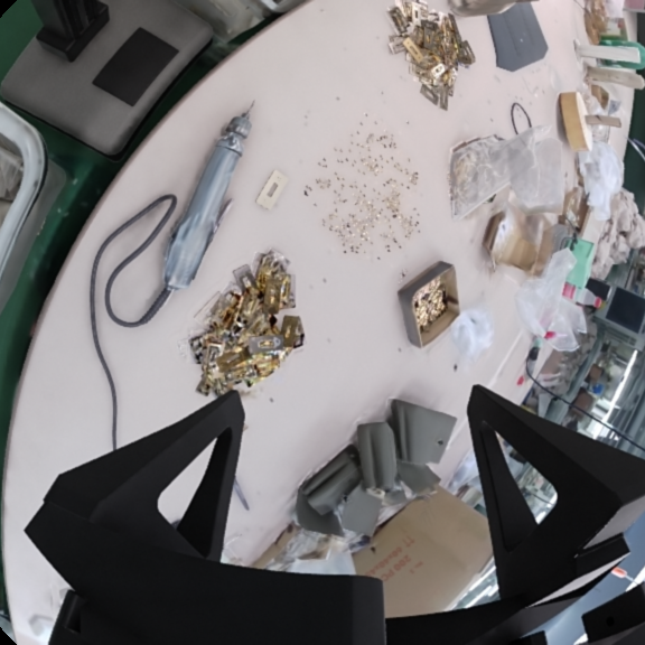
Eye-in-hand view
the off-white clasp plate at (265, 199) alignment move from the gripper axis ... 10.3 cm to the left; 4.6 cm up
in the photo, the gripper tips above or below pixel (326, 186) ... Below
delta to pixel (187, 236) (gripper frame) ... 17.0 cm to the left; 2.2 cm up; 20.9 cm forward
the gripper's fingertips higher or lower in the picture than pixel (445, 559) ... Higher
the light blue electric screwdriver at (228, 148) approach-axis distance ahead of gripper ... 24.4 cm
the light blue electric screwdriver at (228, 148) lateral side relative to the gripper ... Left
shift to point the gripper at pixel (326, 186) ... 3.3 cm to the left; 5.7 cm up
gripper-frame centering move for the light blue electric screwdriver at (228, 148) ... 12.9 cm to the left; 11.1 cm up
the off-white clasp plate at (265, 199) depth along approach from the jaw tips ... 29.2 cm
